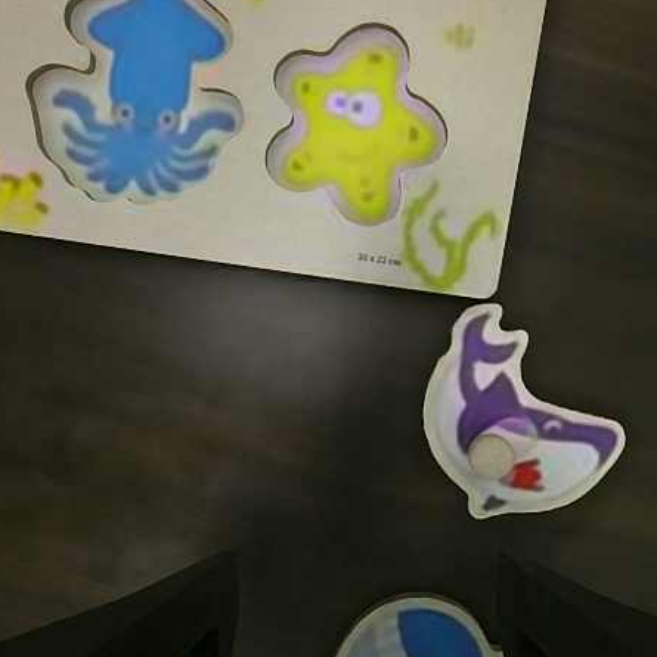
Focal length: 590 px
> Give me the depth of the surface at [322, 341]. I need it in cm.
17
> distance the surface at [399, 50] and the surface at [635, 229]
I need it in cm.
8
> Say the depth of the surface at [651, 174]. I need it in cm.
16
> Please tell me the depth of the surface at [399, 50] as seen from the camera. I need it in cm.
16
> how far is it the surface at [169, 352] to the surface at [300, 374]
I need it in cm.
4
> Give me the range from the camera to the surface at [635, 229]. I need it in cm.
17
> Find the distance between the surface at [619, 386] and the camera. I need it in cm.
17
